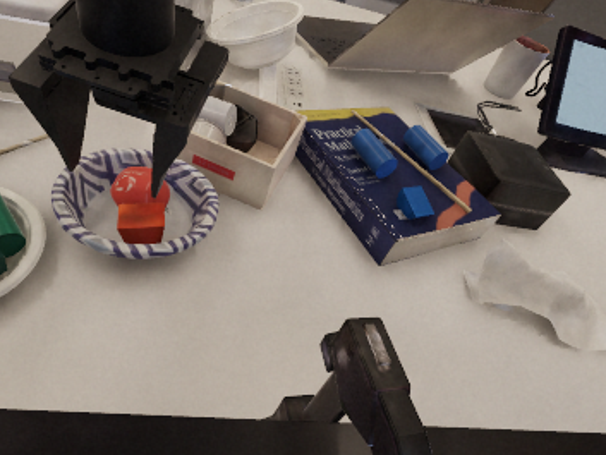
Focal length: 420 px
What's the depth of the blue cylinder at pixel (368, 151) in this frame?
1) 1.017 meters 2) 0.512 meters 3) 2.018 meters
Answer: 2)
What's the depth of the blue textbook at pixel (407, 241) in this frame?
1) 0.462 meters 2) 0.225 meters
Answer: 1)
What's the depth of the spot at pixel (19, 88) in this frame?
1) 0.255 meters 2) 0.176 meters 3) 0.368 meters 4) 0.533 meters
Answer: 1)
